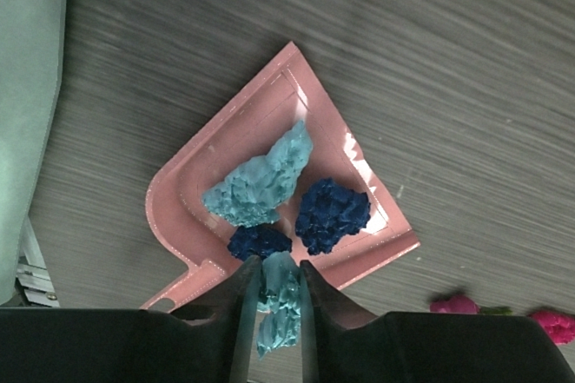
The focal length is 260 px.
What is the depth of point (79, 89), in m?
0.140
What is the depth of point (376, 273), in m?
0.216
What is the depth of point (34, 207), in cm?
19.3
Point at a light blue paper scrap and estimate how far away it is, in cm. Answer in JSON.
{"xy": [278, 321], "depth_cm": 15.3}
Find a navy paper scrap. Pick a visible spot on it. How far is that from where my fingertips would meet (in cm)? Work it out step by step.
Where the fingertips would meet: at (280, 252), depth ~ 14.1 cm
Navy paper scrap: at (328, 205), depth ~ 15.2 cm
Ahead = object depth - fingertip depth = 15.2 - 14.1 = 1.1 cm
Right of the fingertips ~ 2.7 cm
Down from the fingertips ~ -2.6 cm
Straight-line distance = sqrt(ahead**2 + right**2 + down**2) = sqrt(1.1**2 + 2.7**2 + (-2.6)**2) = 3.9 cm
